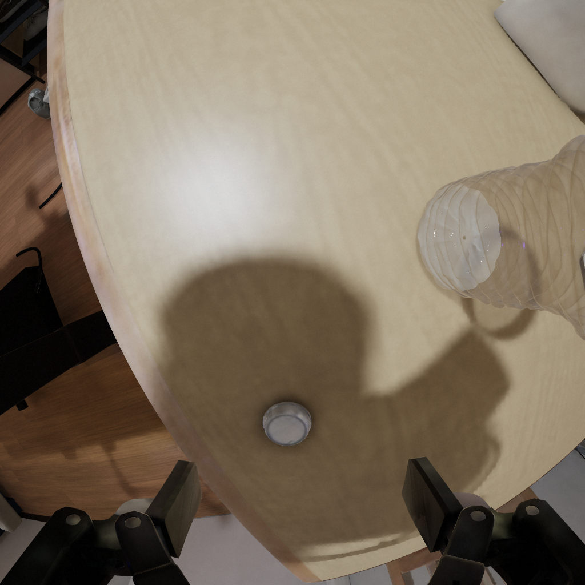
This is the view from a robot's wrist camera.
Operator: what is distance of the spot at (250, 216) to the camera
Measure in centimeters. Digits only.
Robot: 14.8
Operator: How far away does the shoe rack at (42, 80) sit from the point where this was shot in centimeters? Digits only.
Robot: 71.7
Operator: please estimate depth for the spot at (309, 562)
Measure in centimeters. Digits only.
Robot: 19.6
